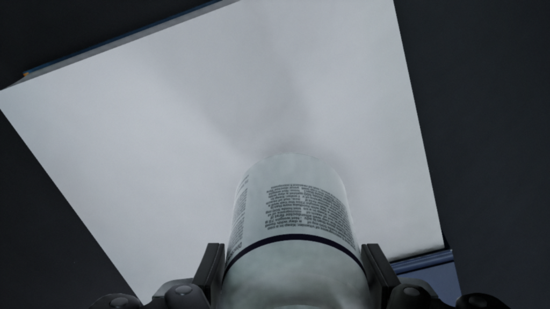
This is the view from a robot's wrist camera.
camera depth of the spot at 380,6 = 221 millimeters
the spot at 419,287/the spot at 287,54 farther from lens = the spot at 287,54
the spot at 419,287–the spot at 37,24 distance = 264 millimeters
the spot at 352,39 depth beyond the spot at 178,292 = 97 millimeters
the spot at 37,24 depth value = 267 millimeters
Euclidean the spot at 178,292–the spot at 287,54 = 145 millimeters
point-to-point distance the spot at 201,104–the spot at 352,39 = 92 millimeters
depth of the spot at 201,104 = 249 millimeters
